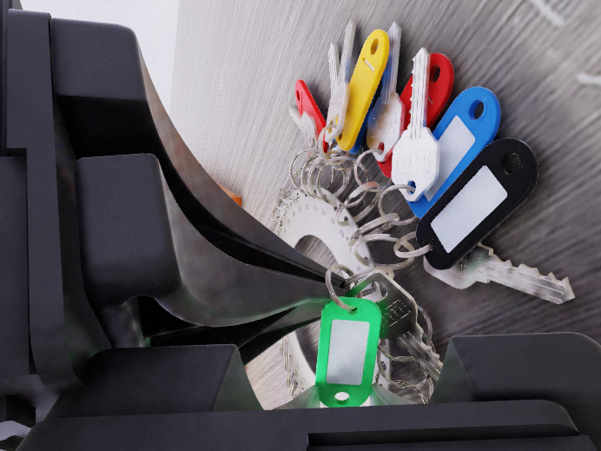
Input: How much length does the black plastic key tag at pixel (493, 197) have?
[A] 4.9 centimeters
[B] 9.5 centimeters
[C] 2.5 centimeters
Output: A
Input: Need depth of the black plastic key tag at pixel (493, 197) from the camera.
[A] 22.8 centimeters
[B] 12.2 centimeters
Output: B
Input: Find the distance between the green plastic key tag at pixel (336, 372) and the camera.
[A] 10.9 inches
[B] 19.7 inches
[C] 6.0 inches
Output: C
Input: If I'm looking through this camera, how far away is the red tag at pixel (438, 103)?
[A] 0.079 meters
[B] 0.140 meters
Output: B
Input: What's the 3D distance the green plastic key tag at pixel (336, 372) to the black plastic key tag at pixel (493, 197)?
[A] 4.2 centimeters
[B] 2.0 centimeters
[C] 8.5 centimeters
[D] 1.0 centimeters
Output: C
